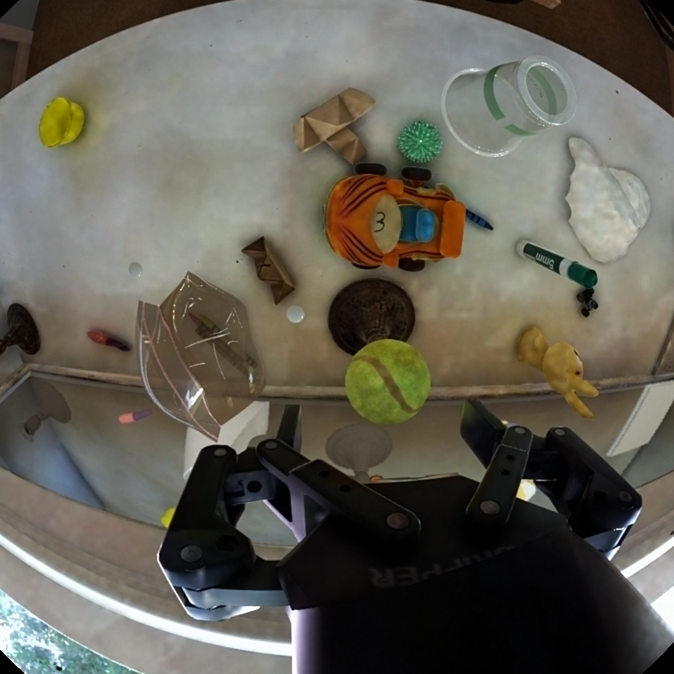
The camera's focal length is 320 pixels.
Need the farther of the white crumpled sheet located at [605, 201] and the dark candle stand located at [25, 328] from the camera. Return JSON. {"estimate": "dark candle stand"}
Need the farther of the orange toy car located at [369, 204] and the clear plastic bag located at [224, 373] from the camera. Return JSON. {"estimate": "clear plastic bag"}
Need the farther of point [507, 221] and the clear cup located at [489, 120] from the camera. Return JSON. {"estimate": "point [507, 221]"}
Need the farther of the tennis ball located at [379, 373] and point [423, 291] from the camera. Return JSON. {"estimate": "point [423, 291]"}
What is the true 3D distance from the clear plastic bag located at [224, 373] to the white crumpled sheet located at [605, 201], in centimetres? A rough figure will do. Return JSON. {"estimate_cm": 42}
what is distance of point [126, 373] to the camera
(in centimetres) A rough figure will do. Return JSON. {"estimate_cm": 37}
